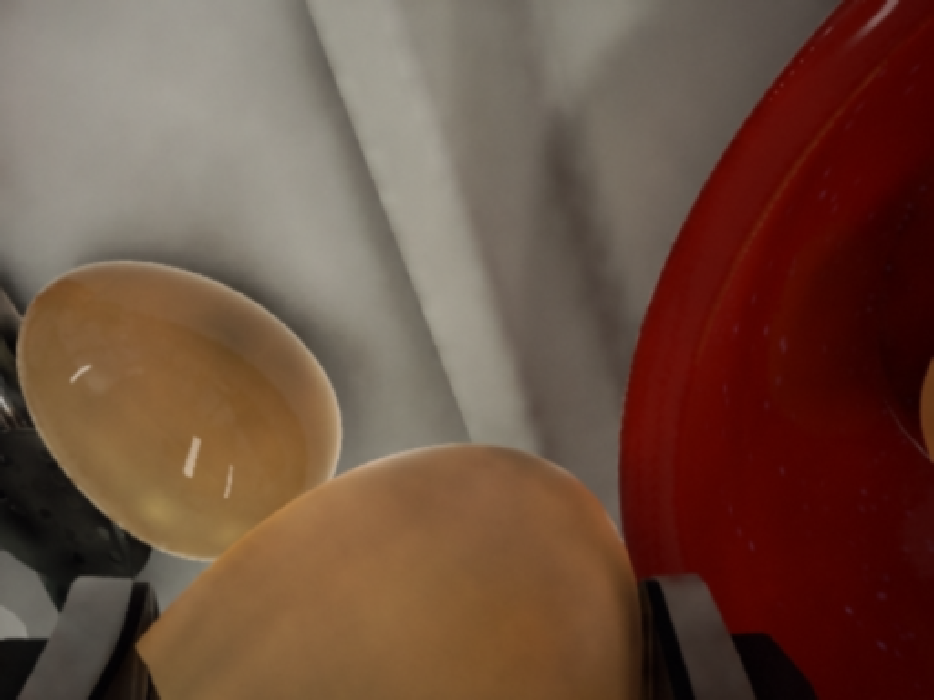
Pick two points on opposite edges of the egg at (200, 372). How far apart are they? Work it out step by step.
True size ≈ 4.5 cm
Endpoints: (62, 470), (277, 319)
Size in pixels = √((277 - 62)² + (470 - 319)²) = 263 px
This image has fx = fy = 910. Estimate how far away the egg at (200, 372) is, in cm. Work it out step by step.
Depth = focal length · true size / size in pixels = 910 · 4.5 / 263 = 15.6 cm
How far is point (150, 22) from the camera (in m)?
0.157
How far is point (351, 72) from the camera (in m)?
0.123
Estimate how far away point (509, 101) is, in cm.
13.9
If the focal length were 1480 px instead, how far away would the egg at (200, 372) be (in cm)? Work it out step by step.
Depth = focal length · true size / size in pixels = 1480 · 4.5 / 263 = 25.3 cm
